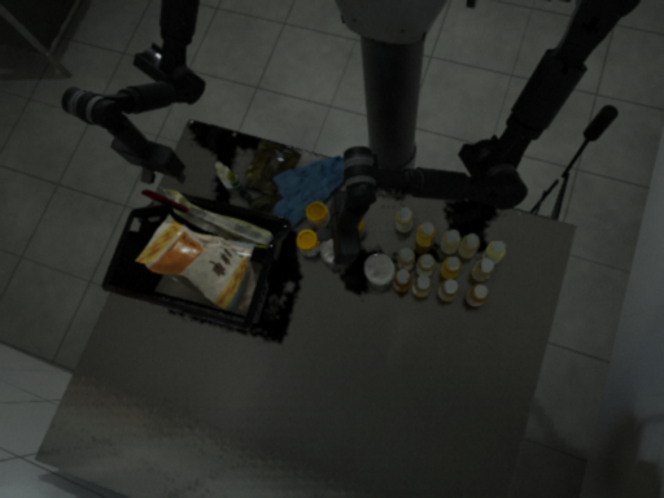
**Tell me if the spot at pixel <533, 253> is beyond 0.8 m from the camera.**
Yes.

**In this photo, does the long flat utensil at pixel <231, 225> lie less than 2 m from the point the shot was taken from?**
Yes.

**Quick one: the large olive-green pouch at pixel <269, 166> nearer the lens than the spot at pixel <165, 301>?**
No.

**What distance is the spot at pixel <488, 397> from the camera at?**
~1.17 m.

